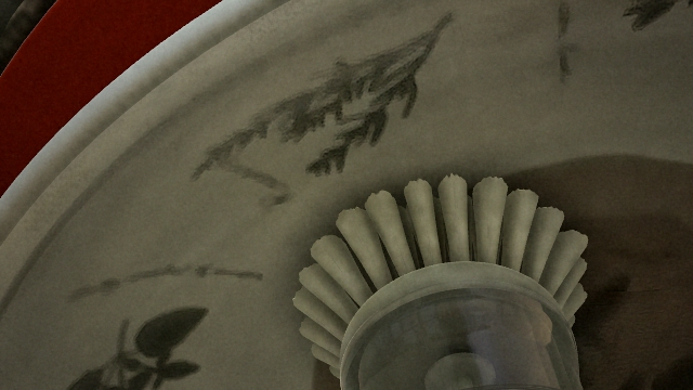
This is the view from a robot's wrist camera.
the point at 292,16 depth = 11.7 cm
the point at 679,345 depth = 22.7 cm
the point at 87,144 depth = 11.8 cm
the point at 466,156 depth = 19.0 cm
the point at 492,207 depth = 18.1 cm
